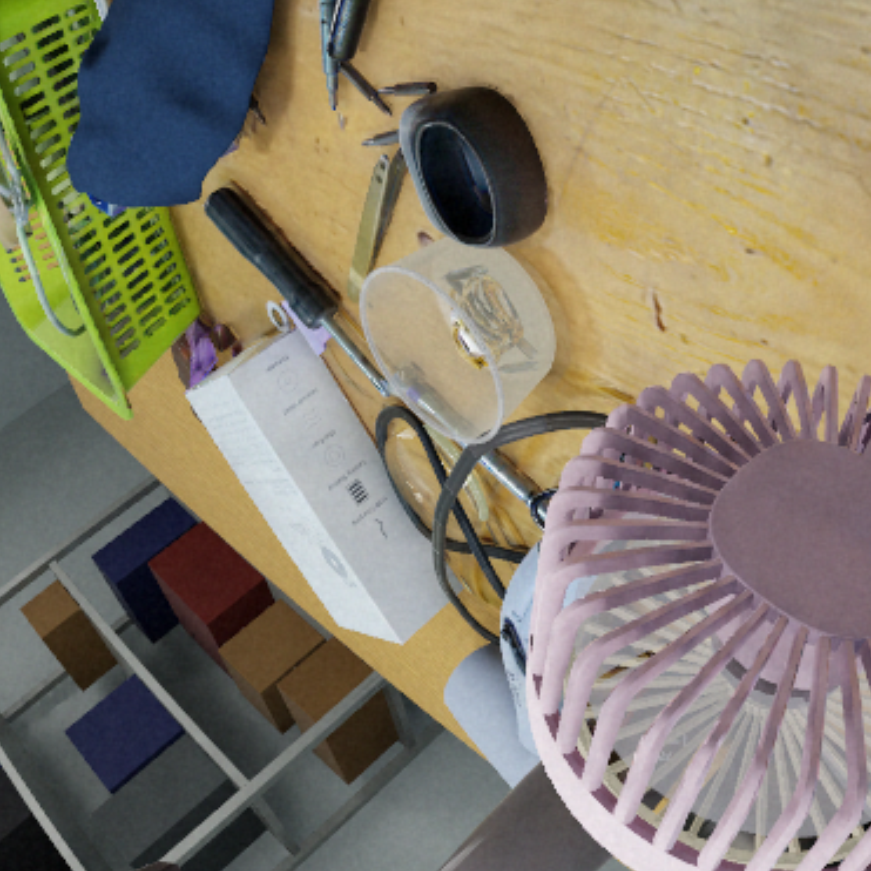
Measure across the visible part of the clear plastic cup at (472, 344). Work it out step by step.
True span: about 6.3 cm
Edges: (390, 262), (525, 397)
Apparent span = sqrt((525 - 390)^2 + (397 - 262)^2) = 191 px
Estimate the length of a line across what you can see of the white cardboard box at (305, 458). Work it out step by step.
True span: about 16.8 cm
Edges: (239, 354), (415, 631)
Apparent span = sqrt((415 - 239)^2 + (631 - 354)^2) = 328 px
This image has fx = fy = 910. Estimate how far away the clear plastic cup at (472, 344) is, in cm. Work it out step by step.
Depth = focal length * true span / apparent span = 910 * 6.3 / 191 = 30.0 cm
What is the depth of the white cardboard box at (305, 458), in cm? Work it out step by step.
Depth = focal length * true span / apparent span = 910 * 16.8 / 328 = 46.6 cm
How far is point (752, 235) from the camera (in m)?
0.225
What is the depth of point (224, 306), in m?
0.496
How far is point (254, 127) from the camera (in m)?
0.360
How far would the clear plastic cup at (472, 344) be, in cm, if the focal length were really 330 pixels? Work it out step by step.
Depth = focal length * true span / apparent span = 330 * 6.3 / 191 = 10.9 cm
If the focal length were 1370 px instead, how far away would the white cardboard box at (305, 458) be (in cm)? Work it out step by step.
Depth = focal length * true span / apparent span = 1370 * 16.8 / 328 = 70.2 cm
